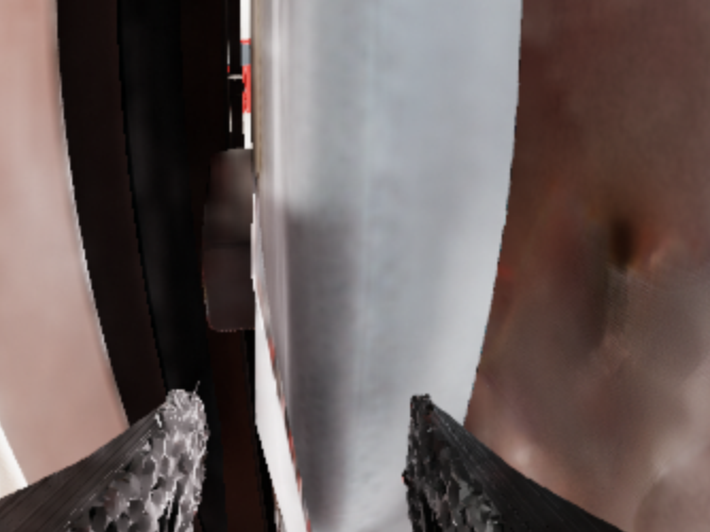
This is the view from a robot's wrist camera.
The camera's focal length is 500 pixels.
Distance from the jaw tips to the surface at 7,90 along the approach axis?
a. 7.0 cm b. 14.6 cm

a

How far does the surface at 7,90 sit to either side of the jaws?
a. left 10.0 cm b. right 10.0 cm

a

